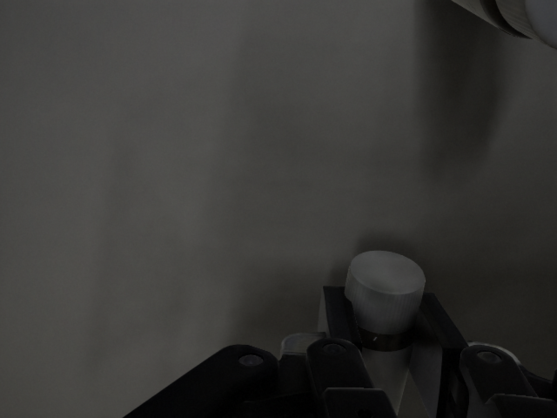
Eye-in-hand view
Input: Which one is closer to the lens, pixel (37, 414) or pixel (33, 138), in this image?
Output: Pixel (33, 138)
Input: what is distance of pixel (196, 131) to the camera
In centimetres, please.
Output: 17.6 cm
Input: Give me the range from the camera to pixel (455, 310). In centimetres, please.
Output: 20.8 cm
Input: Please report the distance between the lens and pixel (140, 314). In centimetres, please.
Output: 21.1 cm
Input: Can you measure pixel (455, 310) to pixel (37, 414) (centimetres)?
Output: 17.4 cm
